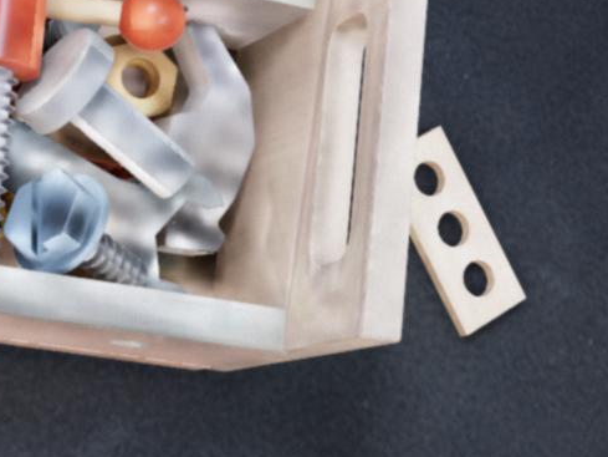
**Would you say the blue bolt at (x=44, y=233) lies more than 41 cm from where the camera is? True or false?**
True

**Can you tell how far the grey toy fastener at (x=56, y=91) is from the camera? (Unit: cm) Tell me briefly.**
I'd say 56.9 cm.

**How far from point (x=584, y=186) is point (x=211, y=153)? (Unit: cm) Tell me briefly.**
About 17.1 cm, straight-line.

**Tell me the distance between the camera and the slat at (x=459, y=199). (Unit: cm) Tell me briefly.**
70.8 cm or so.

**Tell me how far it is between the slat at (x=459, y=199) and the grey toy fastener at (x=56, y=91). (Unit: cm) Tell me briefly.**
About 19.0 cm apart.

